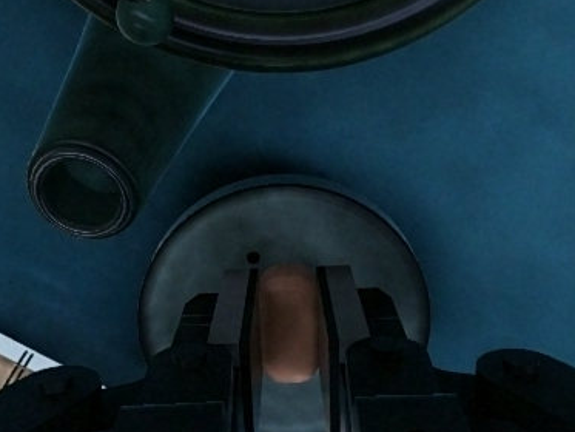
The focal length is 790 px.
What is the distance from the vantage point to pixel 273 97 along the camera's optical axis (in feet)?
0.531

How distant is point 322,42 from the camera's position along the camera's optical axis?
0.092 metres

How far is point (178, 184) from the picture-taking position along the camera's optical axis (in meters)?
0.167

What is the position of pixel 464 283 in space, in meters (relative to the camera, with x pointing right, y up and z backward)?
(0.039, -0.015, -0.174)

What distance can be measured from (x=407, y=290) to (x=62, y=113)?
8.0 cm

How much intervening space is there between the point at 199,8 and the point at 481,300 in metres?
0.108

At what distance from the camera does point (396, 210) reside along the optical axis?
16.9cm

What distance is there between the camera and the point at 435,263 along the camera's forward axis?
0.173m

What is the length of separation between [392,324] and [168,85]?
0.057 m

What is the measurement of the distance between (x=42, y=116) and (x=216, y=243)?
1.77 inches

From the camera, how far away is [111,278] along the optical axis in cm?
17.3

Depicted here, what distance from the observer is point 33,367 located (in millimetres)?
171

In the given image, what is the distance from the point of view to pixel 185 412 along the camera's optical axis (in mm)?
91

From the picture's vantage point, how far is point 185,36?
91 mm

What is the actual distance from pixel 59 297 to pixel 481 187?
0.311ft

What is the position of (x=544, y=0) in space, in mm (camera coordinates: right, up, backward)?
(51, 43, -157)

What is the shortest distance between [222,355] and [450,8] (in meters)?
0.058

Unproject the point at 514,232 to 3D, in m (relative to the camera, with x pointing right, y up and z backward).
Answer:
(0.049, -0.004, -0.171)
